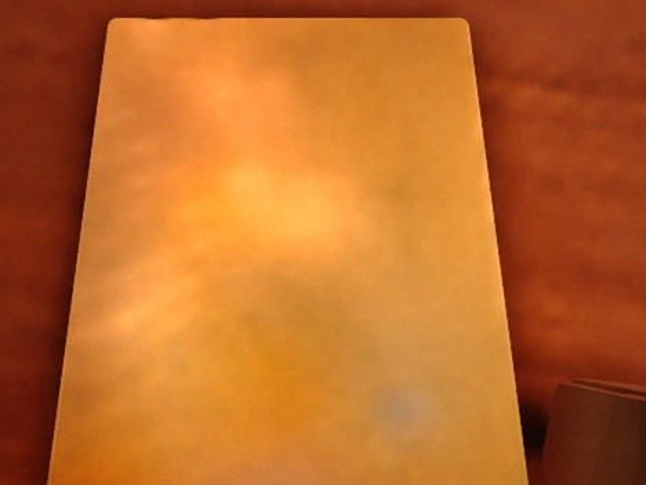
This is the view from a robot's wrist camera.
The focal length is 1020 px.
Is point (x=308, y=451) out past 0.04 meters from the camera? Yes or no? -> yes
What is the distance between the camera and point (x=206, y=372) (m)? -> ~0.09 meters
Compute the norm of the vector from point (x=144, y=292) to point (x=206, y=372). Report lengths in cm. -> ~1 centimeter
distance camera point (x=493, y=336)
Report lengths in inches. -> ~3 inches
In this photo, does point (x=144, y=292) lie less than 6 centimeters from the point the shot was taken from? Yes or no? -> no
